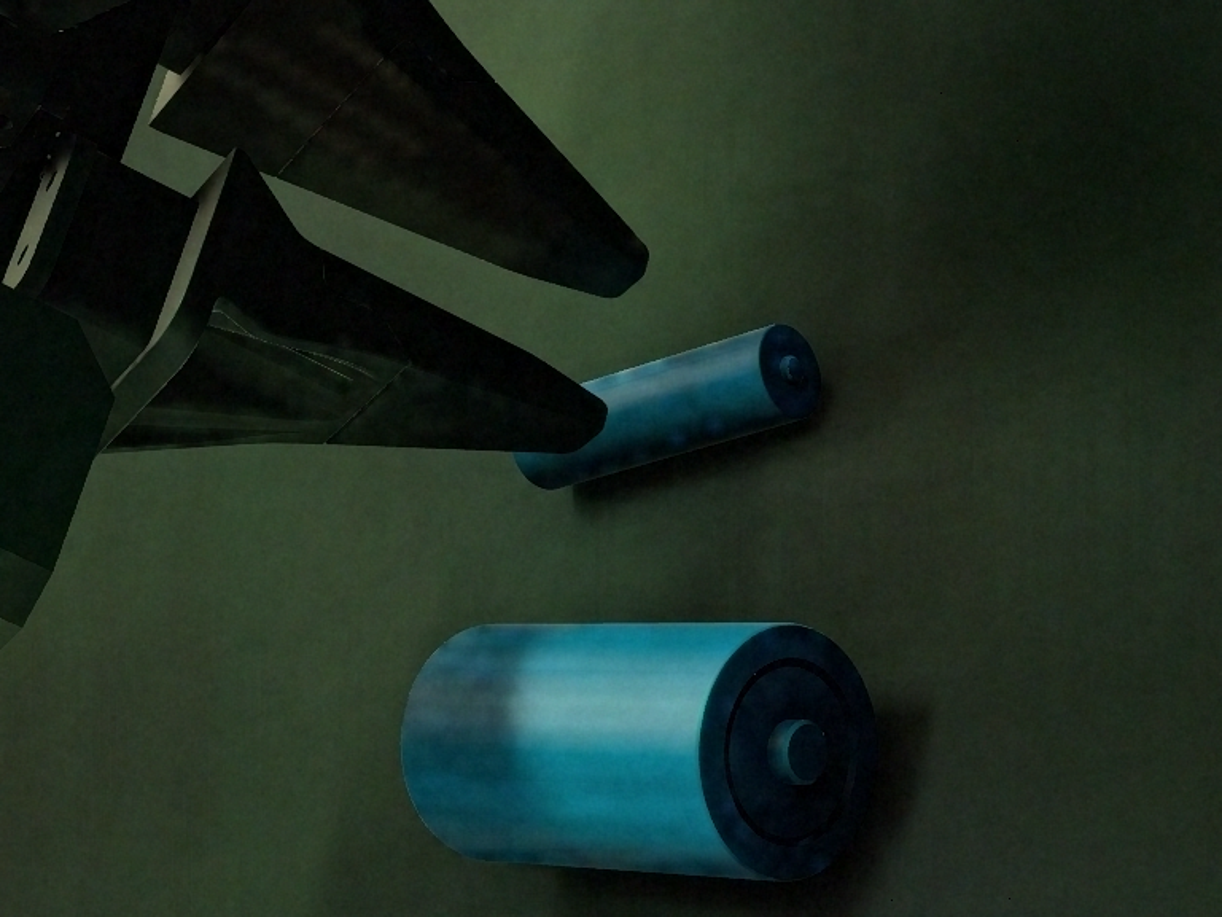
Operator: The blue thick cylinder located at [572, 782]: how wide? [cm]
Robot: About 3.2cm across.
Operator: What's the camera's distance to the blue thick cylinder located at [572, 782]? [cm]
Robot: Depth: 45.9cm.
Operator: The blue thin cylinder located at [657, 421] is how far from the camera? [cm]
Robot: It's about 52.1cm away.
